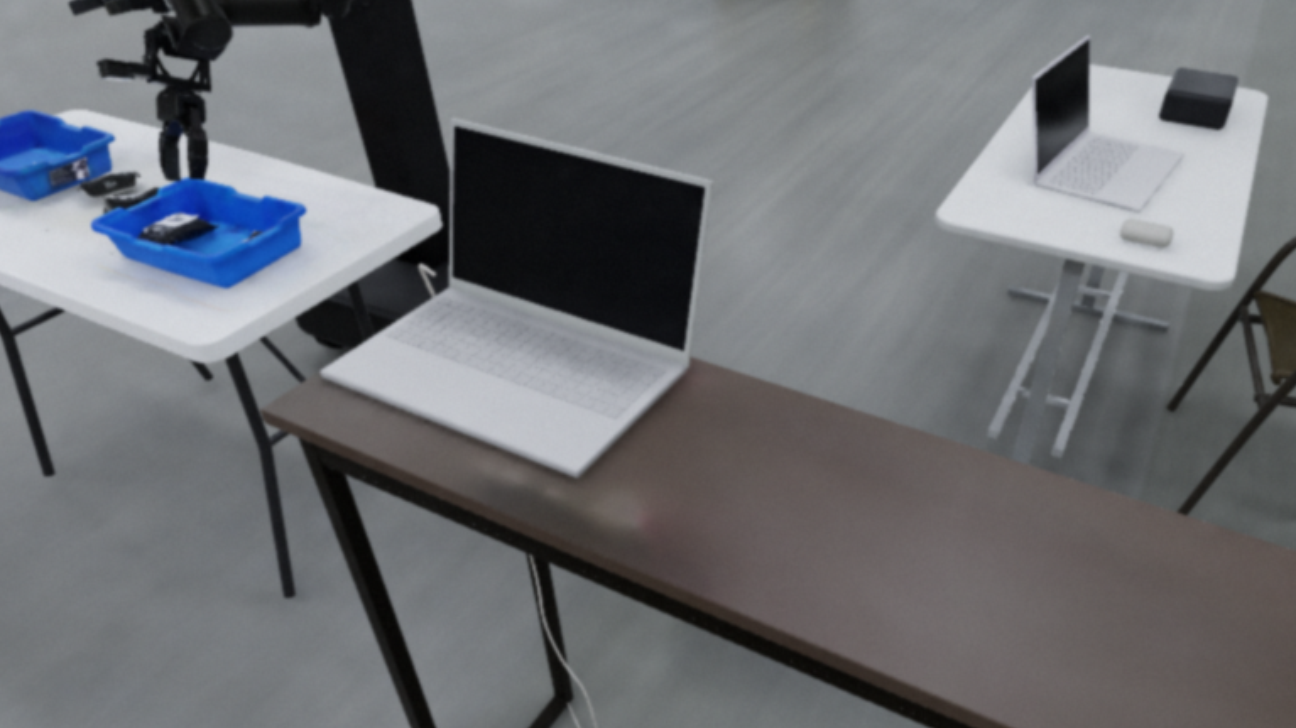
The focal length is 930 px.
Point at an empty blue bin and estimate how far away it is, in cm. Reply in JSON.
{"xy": [44, 141], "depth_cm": 213.9}
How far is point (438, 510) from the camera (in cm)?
102.5
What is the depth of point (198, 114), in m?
1.691
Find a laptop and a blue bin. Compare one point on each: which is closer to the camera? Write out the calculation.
Laptop: pixel (605, 289), depth ≈ 114.5 cm
Blue bin: pixel (208, 200), depth ≈ 186.0 cm
Comparison: 114.5 < 186.0
Closer: laptop
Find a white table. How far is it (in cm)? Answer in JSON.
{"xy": [1043, 225], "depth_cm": 193.9}
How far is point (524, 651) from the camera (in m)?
1.996
